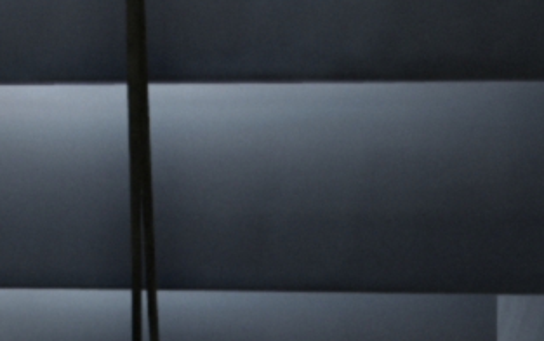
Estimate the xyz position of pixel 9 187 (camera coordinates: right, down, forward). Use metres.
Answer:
(-0.049, 0.004, 0.102)

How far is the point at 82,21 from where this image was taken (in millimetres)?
84

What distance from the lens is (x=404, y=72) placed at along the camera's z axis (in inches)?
3.68

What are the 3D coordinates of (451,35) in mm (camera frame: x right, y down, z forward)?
(26, -21, 94)

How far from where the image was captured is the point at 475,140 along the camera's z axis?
0.115 meters

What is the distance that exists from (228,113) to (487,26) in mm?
44

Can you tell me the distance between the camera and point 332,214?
0.113 m

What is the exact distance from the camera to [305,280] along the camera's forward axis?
0.115 metres

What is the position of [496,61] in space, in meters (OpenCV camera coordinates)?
(0.033, -0.017, 0.096)

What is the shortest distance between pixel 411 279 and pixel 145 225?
0.056 m

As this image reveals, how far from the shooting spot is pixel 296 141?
4.31 inches

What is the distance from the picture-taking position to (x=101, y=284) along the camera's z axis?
10.8cm

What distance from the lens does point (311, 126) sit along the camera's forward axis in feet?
0.359

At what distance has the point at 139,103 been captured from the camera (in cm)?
7.3
